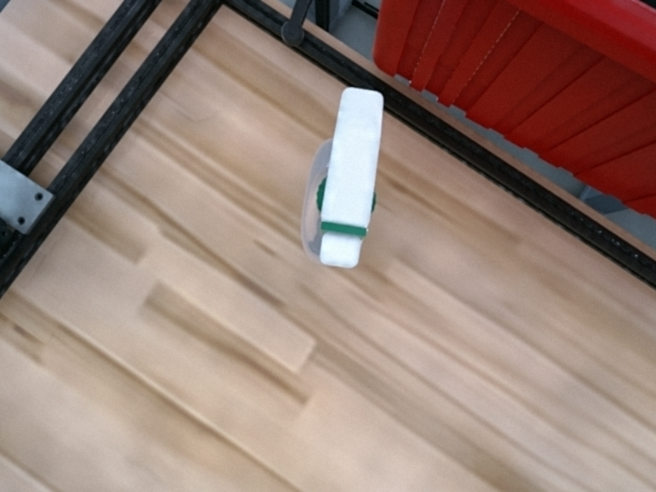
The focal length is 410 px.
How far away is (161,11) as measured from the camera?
0.465 meters

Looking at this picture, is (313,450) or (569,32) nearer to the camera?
(569,32)

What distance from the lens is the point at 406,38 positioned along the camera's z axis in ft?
1.147

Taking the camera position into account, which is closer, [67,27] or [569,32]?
[569,32]

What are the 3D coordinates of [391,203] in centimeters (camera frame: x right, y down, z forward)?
(7.0, -4.7, 44.8)

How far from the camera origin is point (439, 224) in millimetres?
446

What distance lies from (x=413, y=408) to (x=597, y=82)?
0.337m

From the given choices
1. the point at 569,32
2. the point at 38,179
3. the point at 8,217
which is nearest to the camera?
the point at 569,32

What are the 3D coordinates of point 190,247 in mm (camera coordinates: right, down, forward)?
(-147, 2, 442)

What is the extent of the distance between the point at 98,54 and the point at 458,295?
0.462 metres

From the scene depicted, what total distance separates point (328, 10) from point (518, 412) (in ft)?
1.730

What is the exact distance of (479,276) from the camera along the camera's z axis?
1.448 feet

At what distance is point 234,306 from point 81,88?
0.282m

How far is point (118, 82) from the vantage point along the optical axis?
18.00 inches

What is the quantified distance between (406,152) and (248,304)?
0.240 meters

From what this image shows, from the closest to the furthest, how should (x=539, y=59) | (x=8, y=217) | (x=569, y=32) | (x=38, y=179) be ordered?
(x=569, y=32)
(x=539, y=59)
(x=8, y=217)
(x=38, y=179)

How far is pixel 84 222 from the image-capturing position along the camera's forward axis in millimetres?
444

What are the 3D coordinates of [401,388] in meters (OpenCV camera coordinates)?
(0.078, 0.151, 0.431)

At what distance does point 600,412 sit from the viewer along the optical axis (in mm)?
430

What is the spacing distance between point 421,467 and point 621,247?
1.036ft

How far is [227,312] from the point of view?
0.437 meters

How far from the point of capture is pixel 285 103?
45.7cm
